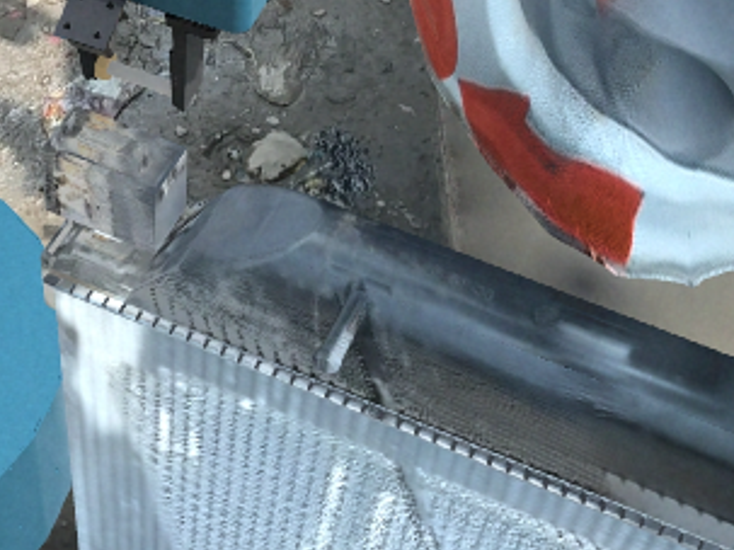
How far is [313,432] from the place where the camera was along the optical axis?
889mm

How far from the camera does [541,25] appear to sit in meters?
1.073

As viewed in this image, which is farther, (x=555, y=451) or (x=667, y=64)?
(x=667, y=64)

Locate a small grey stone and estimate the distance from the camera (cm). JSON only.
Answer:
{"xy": [272, 165], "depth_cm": 217.3}

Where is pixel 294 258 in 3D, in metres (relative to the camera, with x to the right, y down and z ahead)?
(-0.038, -0.009, 0.779)

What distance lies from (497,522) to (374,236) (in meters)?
0.206

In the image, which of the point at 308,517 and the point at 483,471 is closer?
the point at 483,471

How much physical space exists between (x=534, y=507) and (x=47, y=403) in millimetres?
858

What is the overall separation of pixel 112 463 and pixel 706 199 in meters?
0.454

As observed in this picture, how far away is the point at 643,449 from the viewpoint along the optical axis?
76.5cm

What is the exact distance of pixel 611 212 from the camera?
44.38 inches

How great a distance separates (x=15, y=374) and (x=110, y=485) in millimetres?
601

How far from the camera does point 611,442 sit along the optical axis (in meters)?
0.771

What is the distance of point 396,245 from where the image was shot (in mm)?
779

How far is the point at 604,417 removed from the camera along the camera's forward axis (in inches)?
29.91

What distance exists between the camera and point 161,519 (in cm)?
105.3

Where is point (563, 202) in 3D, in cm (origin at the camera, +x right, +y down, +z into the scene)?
(14.9, -5.5, 115.5)

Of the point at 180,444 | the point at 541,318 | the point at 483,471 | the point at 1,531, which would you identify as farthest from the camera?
the point at 1,531
